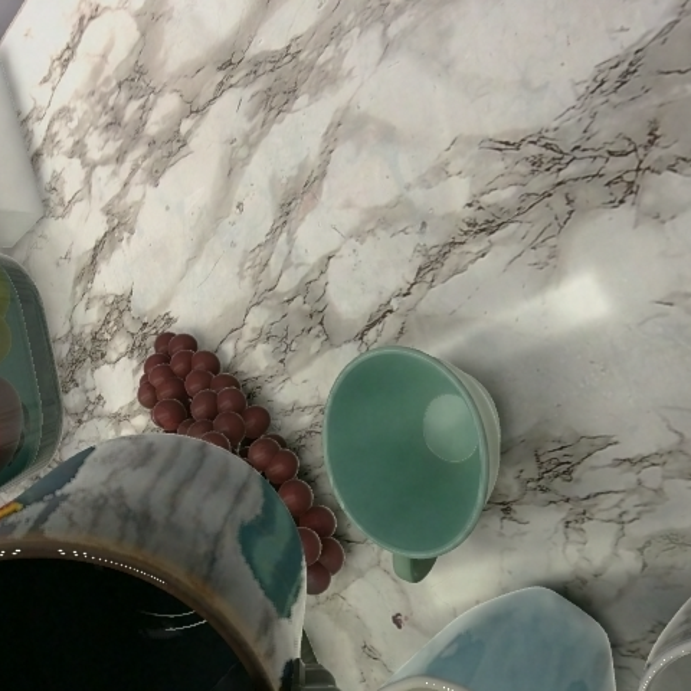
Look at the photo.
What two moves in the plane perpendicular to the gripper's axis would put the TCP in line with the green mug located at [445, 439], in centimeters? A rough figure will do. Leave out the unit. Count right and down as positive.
7, 11
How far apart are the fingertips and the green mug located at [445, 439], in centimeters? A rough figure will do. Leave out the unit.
24
